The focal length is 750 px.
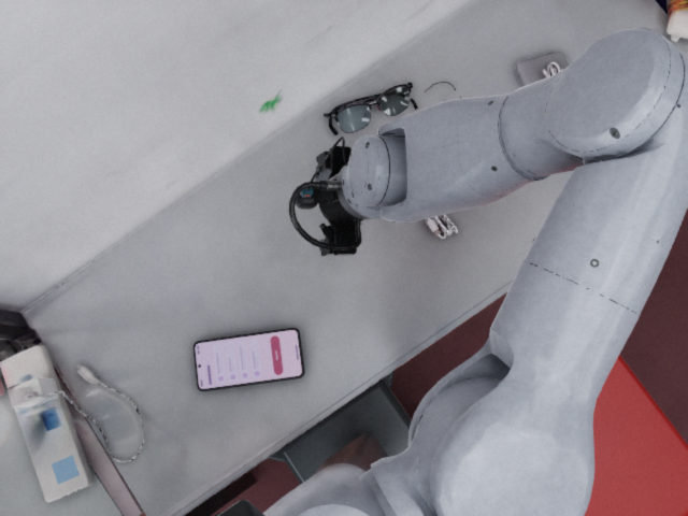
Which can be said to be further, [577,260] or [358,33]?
[358,33]

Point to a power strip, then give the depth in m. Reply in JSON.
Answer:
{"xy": [56, 445], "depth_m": 1.069}

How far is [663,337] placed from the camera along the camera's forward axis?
5.822 ft

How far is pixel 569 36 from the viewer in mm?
1138

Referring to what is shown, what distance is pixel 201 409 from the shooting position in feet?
3.575

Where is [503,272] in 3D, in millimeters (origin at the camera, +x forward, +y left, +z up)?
(1089, -231, -21)

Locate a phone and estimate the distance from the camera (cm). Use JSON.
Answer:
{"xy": [219, 370], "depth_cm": 108.5}

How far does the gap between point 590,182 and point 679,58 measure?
0.103 meters

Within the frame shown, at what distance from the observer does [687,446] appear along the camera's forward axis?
130.0 cm

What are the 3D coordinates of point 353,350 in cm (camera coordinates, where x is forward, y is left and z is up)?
(108.7, -1.3, -13.4)

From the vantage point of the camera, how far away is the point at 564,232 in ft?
1.762

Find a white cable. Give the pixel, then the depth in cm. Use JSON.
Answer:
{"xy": [86, 375], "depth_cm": 110.1}

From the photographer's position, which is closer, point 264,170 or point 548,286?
point 548,286

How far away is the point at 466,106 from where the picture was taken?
69.8cm

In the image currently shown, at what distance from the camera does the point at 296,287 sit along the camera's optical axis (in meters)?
1.108

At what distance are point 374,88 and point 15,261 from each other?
22.36 inches

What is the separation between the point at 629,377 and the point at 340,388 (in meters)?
0.562

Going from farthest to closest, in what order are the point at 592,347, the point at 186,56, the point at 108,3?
the point at 186,56 → the point at 108,3 → the point at 592,347

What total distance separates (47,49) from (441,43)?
0.654m

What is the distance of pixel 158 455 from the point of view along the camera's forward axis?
1.084 metres

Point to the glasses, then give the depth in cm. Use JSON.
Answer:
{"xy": [392, 100], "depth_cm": 112.3}
